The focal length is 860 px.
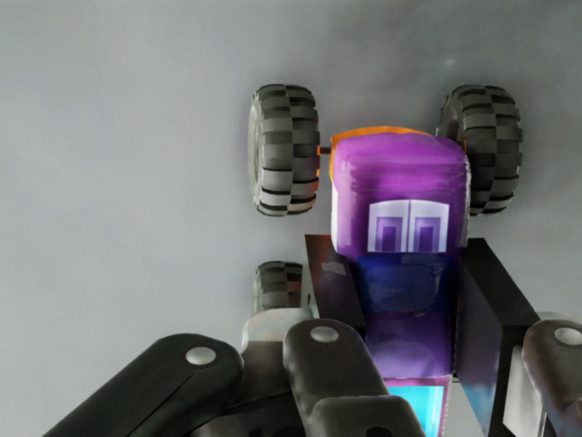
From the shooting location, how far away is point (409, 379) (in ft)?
0.54

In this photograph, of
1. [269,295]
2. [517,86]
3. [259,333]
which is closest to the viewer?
[259,333]

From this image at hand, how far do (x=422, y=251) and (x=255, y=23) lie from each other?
68 mm

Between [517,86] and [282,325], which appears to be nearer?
[282,325]

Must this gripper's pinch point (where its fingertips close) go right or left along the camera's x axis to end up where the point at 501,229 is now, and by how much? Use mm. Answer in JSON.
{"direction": "right", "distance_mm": 33}

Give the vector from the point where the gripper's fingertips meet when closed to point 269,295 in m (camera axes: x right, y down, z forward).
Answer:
(-0.024, 0.004, 0.008)

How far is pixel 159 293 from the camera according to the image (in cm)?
21.8

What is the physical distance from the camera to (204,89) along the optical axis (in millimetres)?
198

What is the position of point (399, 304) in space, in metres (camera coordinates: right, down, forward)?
(0.020, 0.016, 0.156)

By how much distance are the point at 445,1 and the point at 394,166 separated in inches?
2.23

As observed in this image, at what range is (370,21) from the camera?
0.19 meters

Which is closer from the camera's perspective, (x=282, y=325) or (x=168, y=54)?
(x=282, y=325)

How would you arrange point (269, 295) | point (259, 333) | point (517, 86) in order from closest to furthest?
1. point (259, 333)
2. point (269, 295)
3. point (517, 86)

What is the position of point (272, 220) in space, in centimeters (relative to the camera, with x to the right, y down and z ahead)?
(-0.5, 0.0, 21.2)

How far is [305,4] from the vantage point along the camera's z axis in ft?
0.63

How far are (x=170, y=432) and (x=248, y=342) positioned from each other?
28 mm

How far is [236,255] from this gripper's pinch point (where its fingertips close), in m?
0.05

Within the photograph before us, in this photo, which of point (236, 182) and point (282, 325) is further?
point (236, 182)

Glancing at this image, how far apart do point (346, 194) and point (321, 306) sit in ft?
0.08

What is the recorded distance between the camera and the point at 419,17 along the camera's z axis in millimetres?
195

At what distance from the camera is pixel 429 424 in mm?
176

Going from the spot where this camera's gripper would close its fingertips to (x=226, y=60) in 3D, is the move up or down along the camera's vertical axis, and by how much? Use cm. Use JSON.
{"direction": "up", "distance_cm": 4.8}

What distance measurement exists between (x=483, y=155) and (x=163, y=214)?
81mm

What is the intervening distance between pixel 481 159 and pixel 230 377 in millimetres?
76

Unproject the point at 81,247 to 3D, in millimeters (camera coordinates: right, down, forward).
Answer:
(-52, 7, 212)

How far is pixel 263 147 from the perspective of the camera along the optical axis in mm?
165

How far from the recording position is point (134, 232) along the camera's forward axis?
0.21 m
